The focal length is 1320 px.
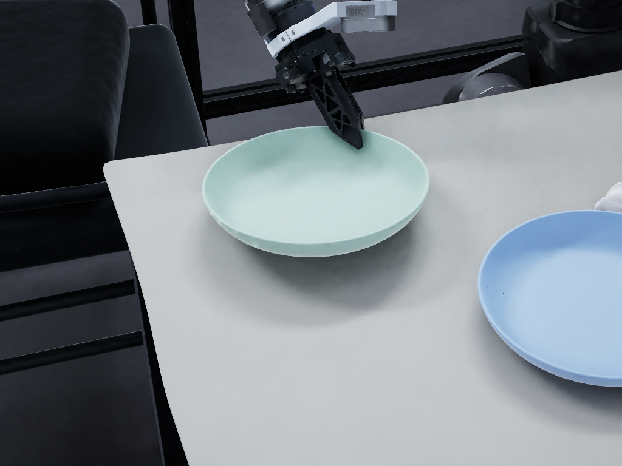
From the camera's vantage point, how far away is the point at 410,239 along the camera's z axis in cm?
112.3

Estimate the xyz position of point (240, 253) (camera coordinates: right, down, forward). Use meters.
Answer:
(-0.060, 0.018, 1.115)

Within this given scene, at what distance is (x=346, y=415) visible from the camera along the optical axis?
97.3 centimetres

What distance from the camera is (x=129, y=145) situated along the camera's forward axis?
5.895 feet

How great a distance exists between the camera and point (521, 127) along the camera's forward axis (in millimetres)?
1242

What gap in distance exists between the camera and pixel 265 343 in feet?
3.39

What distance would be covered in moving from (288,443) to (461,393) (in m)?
0.14

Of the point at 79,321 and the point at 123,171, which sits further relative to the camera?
the point at 79,321

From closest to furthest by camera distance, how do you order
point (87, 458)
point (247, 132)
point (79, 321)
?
point (87, 458), point (79, 321), point (247, 132)

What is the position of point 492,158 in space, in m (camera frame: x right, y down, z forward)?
(0.166, -0.068, 1.206)

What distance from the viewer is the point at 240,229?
3.645ft

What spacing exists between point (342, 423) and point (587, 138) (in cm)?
41.6

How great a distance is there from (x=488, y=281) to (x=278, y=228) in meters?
0.18

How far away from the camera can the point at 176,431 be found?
1.37m

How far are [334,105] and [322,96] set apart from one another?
0.01 m

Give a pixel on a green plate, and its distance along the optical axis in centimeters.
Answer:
[286,173], 118.5 centimeters

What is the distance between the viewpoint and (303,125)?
8.549 ft

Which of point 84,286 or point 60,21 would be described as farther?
point 84,286
